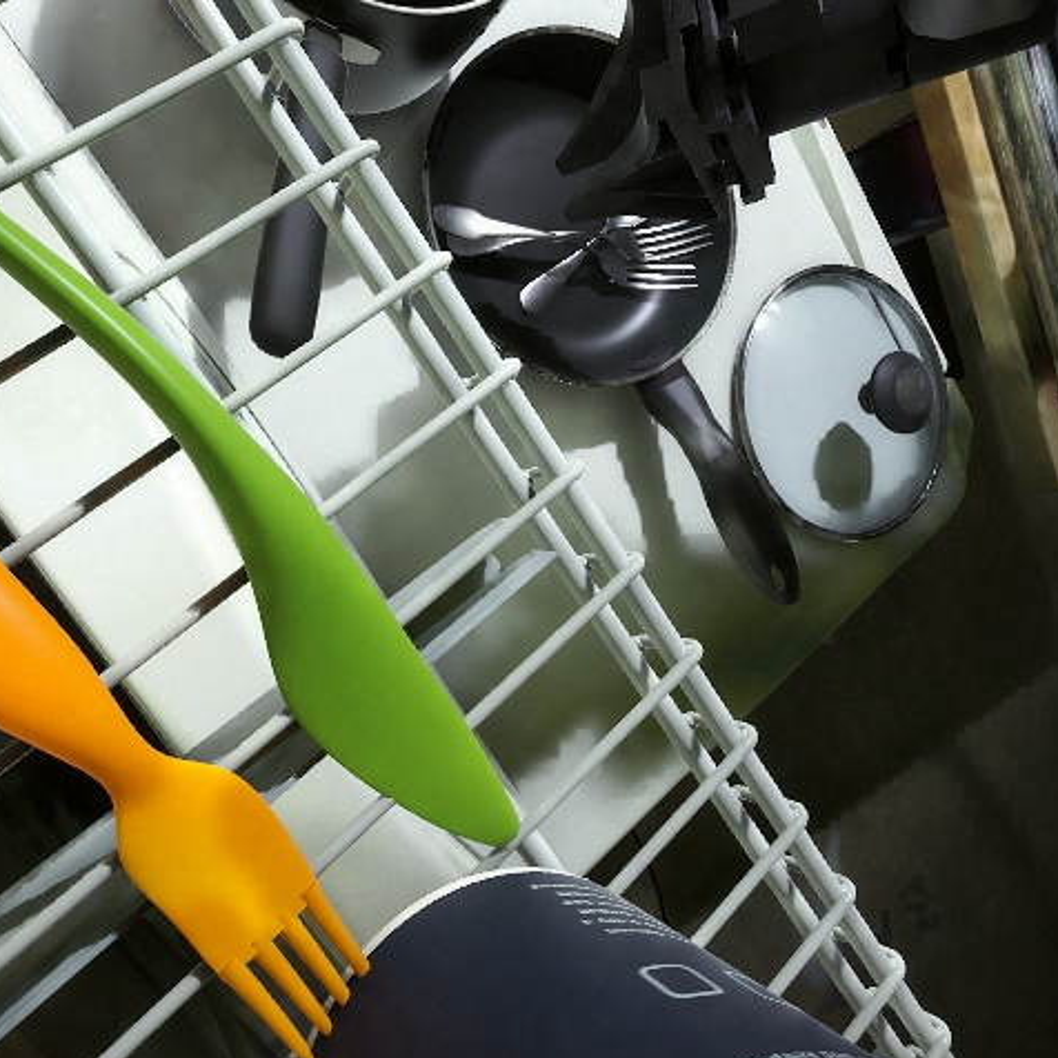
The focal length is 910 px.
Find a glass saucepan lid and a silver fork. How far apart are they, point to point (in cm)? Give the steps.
Glass saucepan lid: at (847, 370), depth ≈ 59.6 cm
Silver fork: at (623, 241), depth ≈ 55.1 cm
Difference in the image plane ≈ 17.1 cm
Depth difference = 59.6 - 55.1 = 4.5 cm
Straight-line distance = sqrt(difference in the image plane^2 + depth difference^2) = sqrt(17.1^2 + 4.5^2) = 17.7 cm
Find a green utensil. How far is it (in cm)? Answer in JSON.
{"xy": [358, 636], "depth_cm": 16.1}
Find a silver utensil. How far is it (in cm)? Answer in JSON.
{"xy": [463, 225], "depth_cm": 49.5}
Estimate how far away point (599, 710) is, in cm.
54.6
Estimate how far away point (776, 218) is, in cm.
61.5
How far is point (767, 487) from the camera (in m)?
0.59
